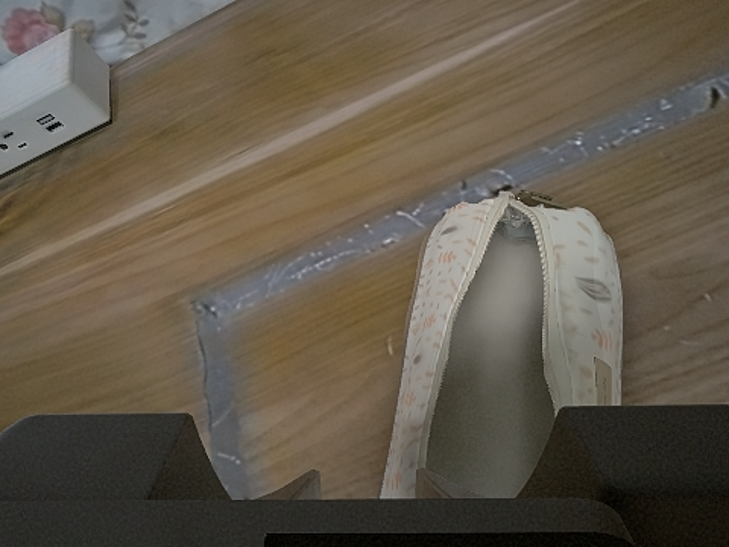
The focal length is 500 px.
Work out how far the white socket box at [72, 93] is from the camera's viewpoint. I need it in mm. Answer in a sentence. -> From where the picture was taken, the white socket box at [72, 93] is about 366 mm away.
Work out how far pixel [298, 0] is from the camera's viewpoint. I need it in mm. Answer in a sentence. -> From where the picture was taken, pixel [298, 0] is about 392 mm away.
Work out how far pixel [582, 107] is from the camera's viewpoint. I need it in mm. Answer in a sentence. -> From where the picture was taken, pixel [582, 107] is about 281 mm away.
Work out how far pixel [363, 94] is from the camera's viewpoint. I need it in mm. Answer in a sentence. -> From where the picture was taken, pixel [363, 94] is about 332 mm away.
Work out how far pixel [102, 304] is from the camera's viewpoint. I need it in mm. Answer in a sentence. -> From where the picture was taken, pixel [102, 304] is about 324 mm away.
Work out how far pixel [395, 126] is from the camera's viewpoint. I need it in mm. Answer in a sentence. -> From where the picture was taken, pixel [395, 126] is about 313 mm away.
